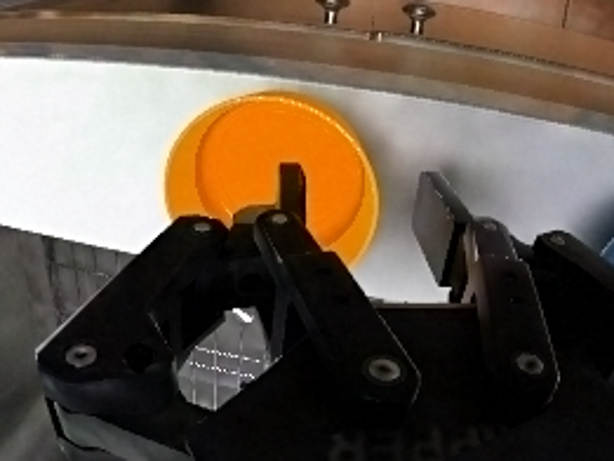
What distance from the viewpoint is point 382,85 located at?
0.19 metres

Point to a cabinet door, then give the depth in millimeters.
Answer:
[415, 19], 422 millimeters

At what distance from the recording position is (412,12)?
413 millimetres

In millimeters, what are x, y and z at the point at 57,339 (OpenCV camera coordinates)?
(-41, 19, 79)

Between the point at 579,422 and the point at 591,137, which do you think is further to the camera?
the point at 591,137

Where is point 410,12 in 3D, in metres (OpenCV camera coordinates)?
(0.092, -0.185, 0.414)

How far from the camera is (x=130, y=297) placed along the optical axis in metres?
0.09

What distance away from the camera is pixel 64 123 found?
0.20 m

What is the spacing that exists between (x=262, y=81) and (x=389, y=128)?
5.0 centimetres

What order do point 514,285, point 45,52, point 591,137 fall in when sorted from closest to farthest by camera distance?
point 514,285, point 591,137, point 45,52

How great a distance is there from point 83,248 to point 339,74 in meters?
0.44

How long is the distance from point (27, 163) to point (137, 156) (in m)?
0.06

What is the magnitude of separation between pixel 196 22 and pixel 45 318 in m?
0.40

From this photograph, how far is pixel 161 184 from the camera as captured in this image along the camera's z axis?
21.2 centimetres

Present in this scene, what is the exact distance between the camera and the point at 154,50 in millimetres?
212

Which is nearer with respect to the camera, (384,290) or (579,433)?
(579,433)

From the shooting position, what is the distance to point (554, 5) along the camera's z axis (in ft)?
3.08

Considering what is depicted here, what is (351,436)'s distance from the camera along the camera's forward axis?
0.07 m
